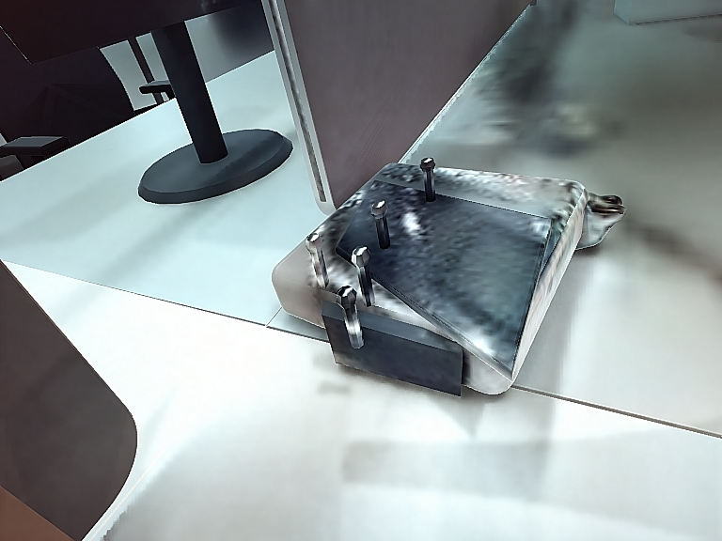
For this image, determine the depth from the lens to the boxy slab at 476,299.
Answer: 220 mm
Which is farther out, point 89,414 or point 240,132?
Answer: Point 240,132
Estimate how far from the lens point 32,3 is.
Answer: 345 mm
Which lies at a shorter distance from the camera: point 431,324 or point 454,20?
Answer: Point 431,324
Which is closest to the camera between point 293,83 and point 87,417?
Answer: Point 87,417
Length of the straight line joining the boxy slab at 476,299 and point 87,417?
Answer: 187 mm
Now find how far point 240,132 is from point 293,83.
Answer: 407 mm
